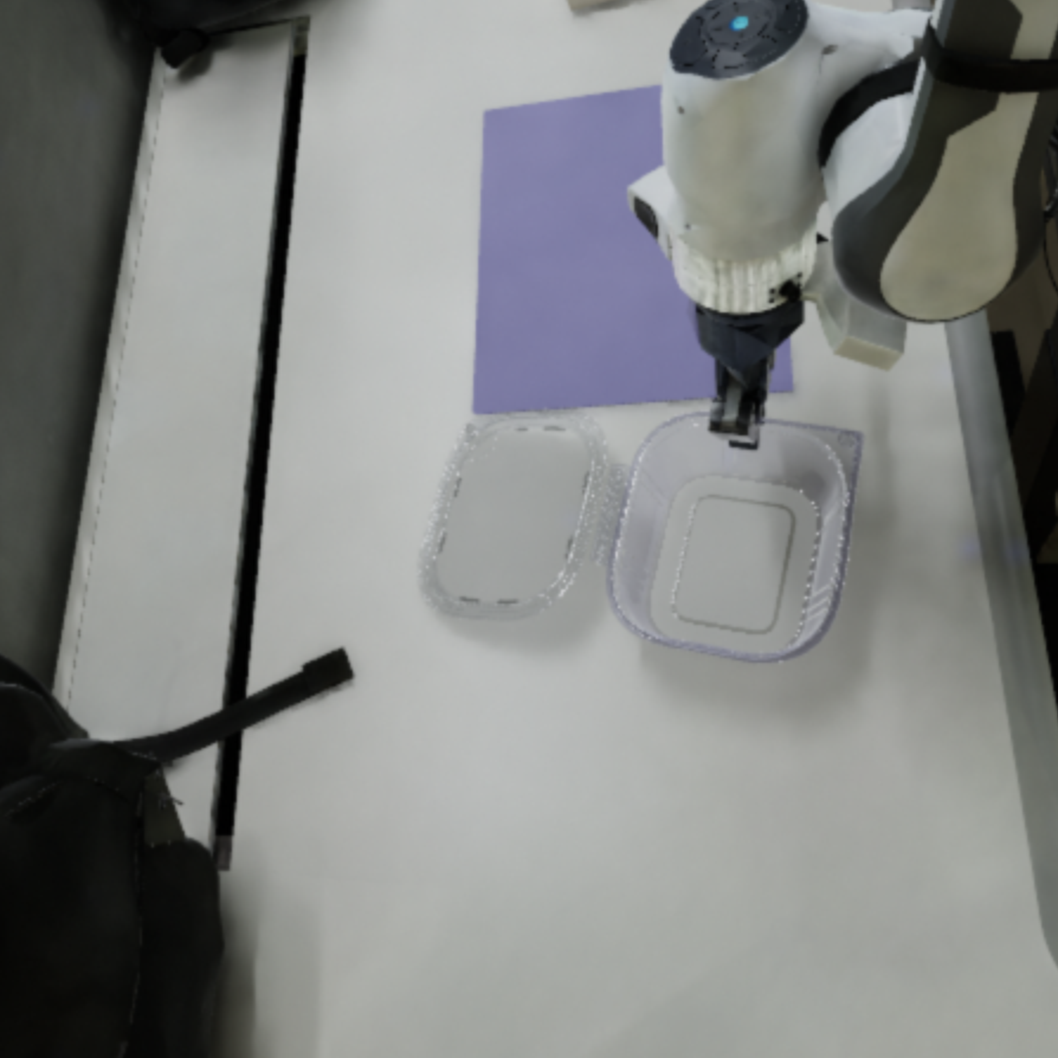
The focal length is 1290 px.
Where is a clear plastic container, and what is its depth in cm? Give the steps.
Pixel: (706, 531)
Edge pixels: (598, 517), (849, 552)
Size in pixels = √((849 - 598)² + (552 - 517)²) = 253 px
Real size ≈ 17.9 cm
Depth = focal length · real size / size in pixels = 1290 · 17.9 / 253 = 91.3 cm
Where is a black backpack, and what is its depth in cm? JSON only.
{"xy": [3, 917], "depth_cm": 68.5}
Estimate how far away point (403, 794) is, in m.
0.95
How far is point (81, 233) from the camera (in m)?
1.19
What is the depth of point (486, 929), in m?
0.90
